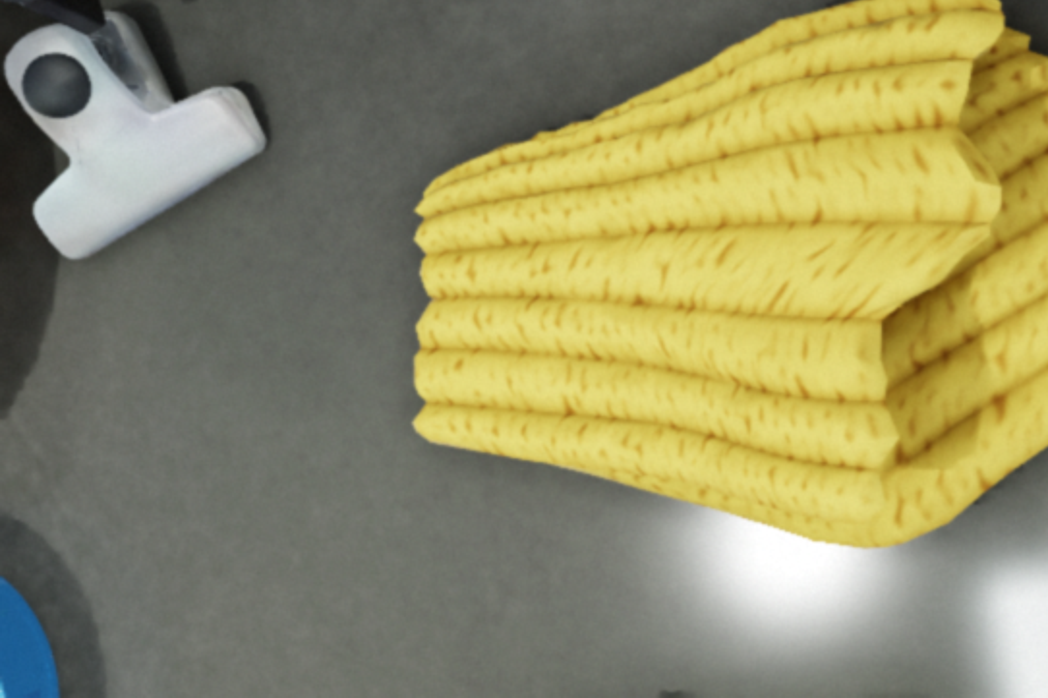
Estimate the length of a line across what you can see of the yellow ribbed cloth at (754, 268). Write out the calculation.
True size ≈ 14.8 cm
Endpoints: (670, 81), (880, 546)
Apparent size = √((880 - 670)² + (546 - 81)²) = 510 px
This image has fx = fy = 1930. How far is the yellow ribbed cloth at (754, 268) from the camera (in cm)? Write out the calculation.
Depth = focal length × true size / apparent size = 1930 × 14.8 / 510 = 56.0 cm
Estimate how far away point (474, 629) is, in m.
0.631
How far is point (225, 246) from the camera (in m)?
0.656
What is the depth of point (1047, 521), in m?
0.563
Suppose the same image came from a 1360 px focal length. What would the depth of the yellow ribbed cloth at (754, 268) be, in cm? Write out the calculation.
Depth = focal length × true size / apparent size = 1360 × 14.8 / 510 = 39.5 cm
